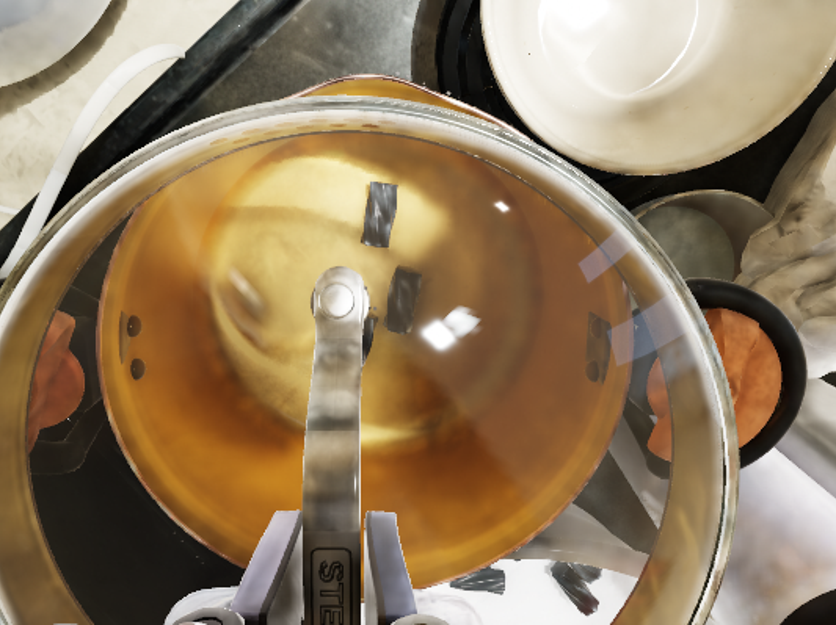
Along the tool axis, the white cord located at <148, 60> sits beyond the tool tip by 20.0 cm.
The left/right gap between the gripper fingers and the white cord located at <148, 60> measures 11.0 cm to the left.
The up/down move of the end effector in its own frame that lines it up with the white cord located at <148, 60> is 16.2 cm up.
